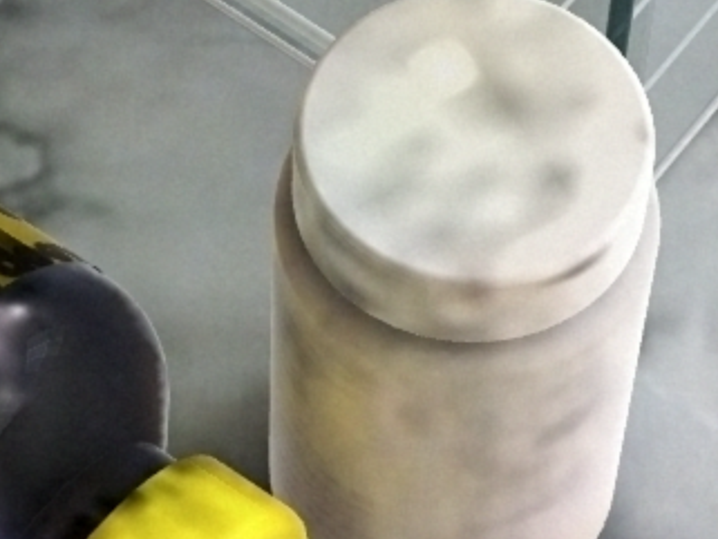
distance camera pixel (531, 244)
Somewhere near 455 mm.

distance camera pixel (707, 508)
Somewhere near 542 mm.

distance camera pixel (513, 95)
Somewhere near 467 mm.

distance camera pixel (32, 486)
Somewhere near 466 mm.

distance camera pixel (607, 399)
Somewhere near 491 mm.

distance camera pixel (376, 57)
Somewhere near 470 mm.

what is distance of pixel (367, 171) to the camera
I'd estimate 461 mm.

